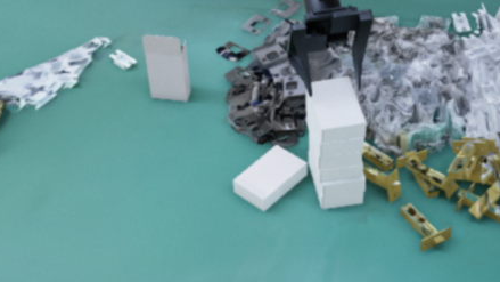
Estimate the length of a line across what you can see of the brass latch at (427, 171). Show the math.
Physical span ≈ 9.1 cm
Endpoints: (410, 158), (454, 191)
Apparent span = √((454 − 410)² + (191 − 158)²) = 55 px
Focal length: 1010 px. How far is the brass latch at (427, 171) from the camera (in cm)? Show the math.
Depth = focal length × physical span ÷ apparent span = 1010 × 9.1 ÷ 55 = 167.1 cm
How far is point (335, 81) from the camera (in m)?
1.644
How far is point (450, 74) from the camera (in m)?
1.850
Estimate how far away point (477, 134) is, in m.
1.733
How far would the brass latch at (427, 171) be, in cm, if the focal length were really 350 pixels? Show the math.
Depth = focal length × physical span ÷ apparent span = 350 × 9.1 ÷ 55 = 57.9 cm
